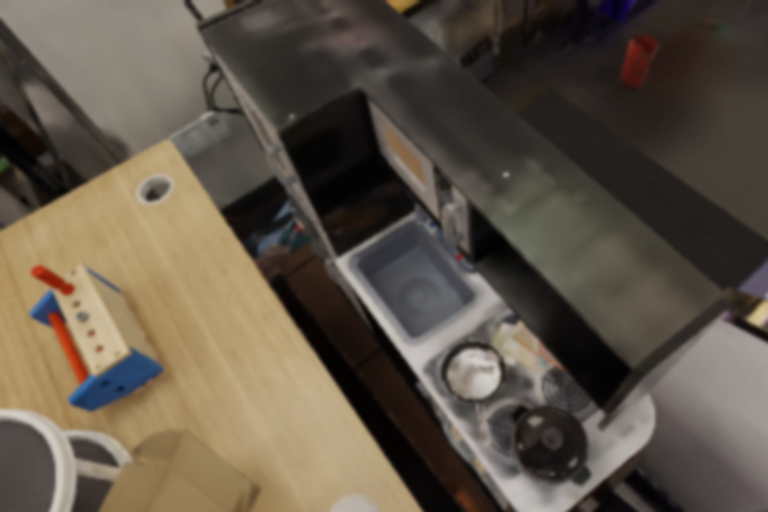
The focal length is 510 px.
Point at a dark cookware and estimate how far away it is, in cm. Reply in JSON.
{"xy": [536, 449], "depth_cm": 79.9}
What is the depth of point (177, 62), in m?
1.63
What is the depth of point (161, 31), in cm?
153.8
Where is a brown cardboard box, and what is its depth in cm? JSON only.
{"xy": [177, 510], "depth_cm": 79.7}
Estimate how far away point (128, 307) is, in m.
1.09
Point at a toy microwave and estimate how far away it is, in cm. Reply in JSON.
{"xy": [440, 202], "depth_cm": 79.7}
